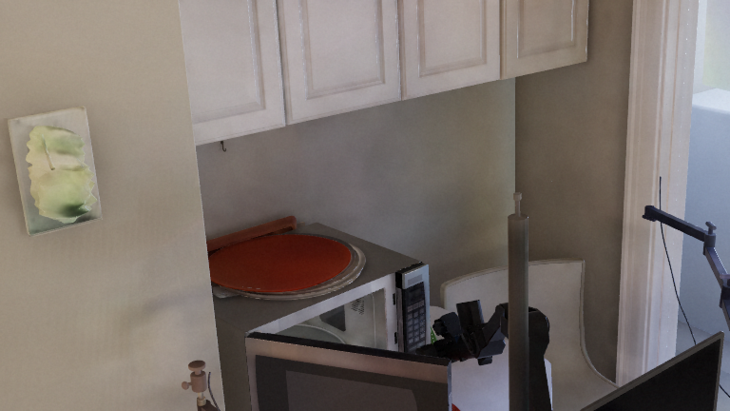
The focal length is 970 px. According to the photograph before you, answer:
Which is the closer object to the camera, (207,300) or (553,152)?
(207,300)

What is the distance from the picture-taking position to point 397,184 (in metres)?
2.969

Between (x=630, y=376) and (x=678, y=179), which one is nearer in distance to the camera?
(x=678, y=179)

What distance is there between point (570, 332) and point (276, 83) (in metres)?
1.350

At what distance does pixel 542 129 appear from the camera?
3.093 meters

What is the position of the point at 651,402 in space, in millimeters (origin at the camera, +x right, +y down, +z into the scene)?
(441, 304, 1490)

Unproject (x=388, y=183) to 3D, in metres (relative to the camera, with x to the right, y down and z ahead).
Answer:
(0.071, -0.068, 2.946)

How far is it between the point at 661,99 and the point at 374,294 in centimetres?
97.4

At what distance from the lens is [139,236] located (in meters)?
1.868

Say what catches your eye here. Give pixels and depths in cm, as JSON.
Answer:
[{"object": "red round mat", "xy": [247, 259], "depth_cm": 249.5}, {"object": "greyish round disc", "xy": [361, 264], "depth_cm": 243.5}]

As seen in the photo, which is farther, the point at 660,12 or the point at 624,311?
the point at 624,311

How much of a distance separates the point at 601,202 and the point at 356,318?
906 millimetres

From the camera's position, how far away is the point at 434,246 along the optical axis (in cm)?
312.3

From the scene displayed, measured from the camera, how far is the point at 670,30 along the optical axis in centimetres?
261.0

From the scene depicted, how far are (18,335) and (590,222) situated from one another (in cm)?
182.9

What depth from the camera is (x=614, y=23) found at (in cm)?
274.9

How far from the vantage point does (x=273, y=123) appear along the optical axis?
7.497 ft

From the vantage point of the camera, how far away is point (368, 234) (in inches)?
116.22
